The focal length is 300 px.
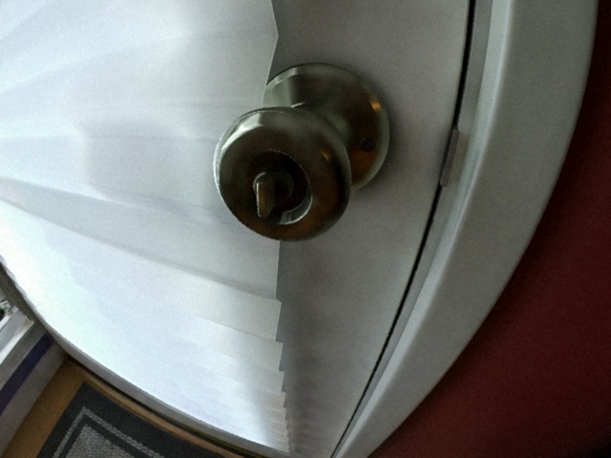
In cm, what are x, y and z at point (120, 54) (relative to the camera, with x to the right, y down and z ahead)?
(-10.7, -10.1, 13.2)

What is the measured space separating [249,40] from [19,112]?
235 mm

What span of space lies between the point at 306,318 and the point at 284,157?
0.521 ft

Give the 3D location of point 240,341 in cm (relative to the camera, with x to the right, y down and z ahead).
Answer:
(-5.6, 9.6, 24.4)

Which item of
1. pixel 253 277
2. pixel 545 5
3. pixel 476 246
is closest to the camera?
pixel 545 5

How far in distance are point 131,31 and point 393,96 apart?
13.8 cm

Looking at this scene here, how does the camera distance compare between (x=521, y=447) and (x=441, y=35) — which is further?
(x=521, y=447)

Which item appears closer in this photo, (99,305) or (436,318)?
(436,318)

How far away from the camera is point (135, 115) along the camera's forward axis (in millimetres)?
139

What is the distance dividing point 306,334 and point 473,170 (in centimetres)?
18.0

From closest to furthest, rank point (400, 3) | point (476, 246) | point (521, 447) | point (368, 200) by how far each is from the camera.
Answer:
point (400, 3), point (476, 246), point (368, 200), point (521, 447)

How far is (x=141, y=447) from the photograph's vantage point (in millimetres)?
654

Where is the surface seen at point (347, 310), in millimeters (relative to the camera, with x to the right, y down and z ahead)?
(30, 57, 205)

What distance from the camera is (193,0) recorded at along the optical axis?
99 mm

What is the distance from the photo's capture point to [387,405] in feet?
0.785

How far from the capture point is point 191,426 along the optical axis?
70.3 cm

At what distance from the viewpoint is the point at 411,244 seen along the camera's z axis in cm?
16.0

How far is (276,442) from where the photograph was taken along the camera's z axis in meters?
0.426

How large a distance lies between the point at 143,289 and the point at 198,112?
17.8cm

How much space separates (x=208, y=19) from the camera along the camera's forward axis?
108 millimetres

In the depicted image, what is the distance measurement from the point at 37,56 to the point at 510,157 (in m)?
0.300

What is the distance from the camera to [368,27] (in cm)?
10.5

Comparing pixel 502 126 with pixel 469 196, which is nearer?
pixel 502 126
